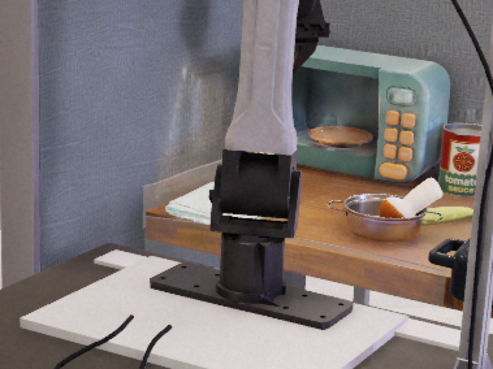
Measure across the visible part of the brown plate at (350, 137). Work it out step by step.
Real span: about 8.7 cm
Endpoints: (311, 137), (373, 137)
Apparent span = 373 - 311 = 62 px
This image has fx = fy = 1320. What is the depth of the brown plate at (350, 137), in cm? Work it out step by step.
Distance from the camera = focal length * real span / apparent span = 1320 * 8.7 / 62 = 185.2 cm
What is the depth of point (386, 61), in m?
1.769
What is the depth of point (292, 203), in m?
1.270
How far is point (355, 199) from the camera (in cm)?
157.4
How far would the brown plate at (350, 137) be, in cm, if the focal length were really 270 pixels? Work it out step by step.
Distance from the camera = focal length * real span / apparent span = 270 * 8.7 / 62 = 37.9 cm
